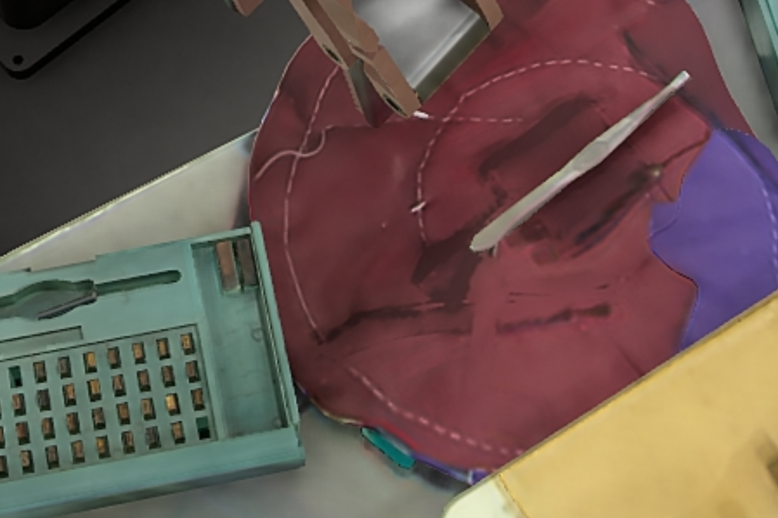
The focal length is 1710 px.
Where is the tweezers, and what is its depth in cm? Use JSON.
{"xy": [513, 215], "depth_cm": 50.9}
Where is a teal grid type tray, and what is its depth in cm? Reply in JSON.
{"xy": [255, 420], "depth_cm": 48.6}
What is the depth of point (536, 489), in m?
0.431
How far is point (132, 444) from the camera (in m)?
0.475
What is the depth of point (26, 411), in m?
0.480
